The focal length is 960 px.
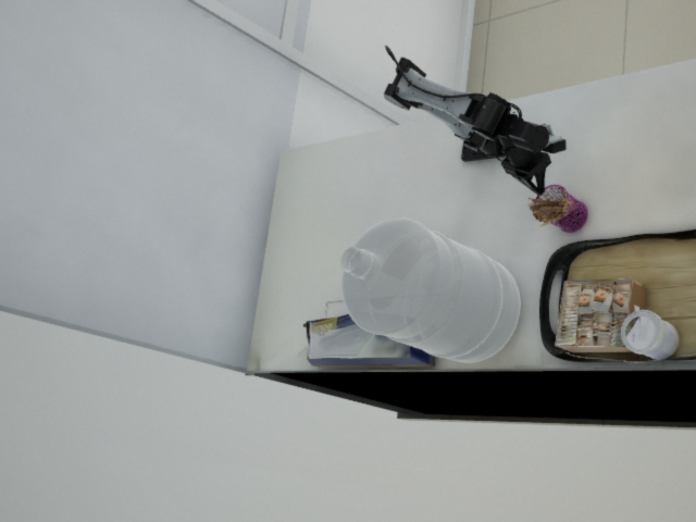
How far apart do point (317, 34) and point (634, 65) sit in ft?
3.60

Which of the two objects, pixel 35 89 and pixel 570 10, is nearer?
pixel 35 89

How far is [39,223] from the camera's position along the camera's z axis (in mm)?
2410

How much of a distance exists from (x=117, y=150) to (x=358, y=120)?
3.303 ft

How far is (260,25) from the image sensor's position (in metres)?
3.03

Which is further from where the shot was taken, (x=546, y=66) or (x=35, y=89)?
(x=546, y=66)

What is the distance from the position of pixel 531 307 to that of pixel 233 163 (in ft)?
3.56

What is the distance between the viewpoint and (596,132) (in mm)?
2265

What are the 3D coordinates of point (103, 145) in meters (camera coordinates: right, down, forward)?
(-0.648, -0.307, 2.566)

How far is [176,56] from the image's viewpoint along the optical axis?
2772 mm

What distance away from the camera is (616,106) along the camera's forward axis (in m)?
2.25

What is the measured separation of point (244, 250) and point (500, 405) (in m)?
0.92

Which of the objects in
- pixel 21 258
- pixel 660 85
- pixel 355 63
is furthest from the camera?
pixel 355 63

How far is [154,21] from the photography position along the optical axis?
2725 millimetres

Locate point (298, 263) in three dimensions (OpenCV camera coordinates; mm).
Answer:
(-146, 8, 2846)

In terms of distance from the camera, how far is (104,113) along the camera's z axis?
8.455ft

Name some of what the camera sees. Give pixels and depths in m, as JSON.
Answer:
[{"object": "white jar", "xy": [671, 344], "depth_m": 1.952}, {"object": "clear water jug", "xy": [479, 296], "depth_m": 2.125}]

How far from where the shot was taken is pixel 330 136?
3.22 meters
